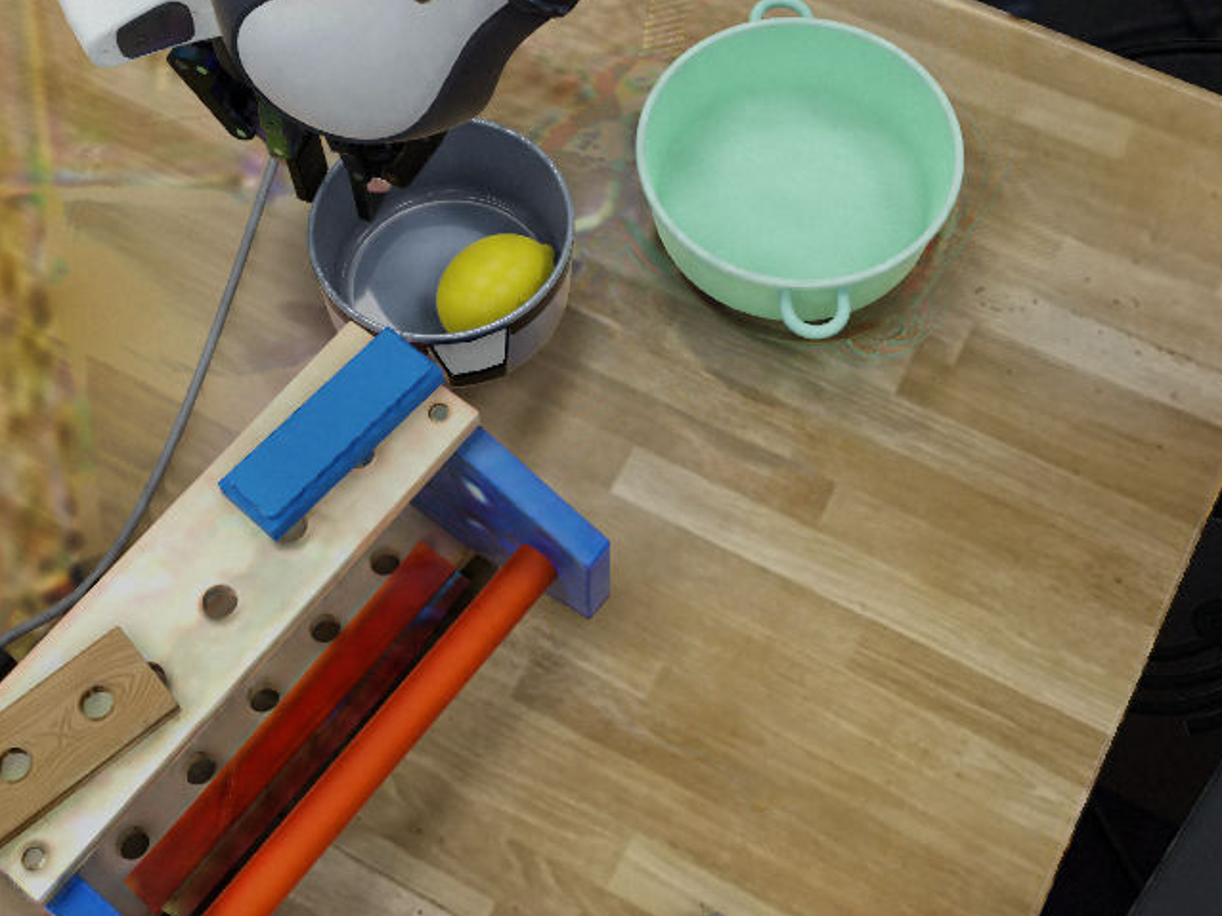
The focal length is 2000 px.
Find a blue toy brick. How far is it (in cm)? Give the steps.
Pixel: (345, 400)
Edge pixels: (245, 514), (417, 350)
Apparent span = √((417 - 245)² + (514 - 350)²) = 238 px
Real span ≈ 9.5 cm
Distance from the camera = focal length · real span / apparent span = 2000 · 9.5 / 238 = 79.8 cm
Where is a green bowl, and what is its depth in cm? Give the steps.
Pixel: (750, 209)
Edge pixels: (666, 70), (919, 255)
Apparent span = √((919 - 666)² + (255 - 70)²) = 313 px
Real span ≈ 15.6 cm
Distance from the camera = focal length · real span / apparent span = 2000 · 15.6 / 313 = 99.7 cm
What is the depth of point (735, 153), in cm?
100.9
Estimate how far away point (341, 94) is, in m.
0.626
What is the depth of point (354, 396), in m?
0.798
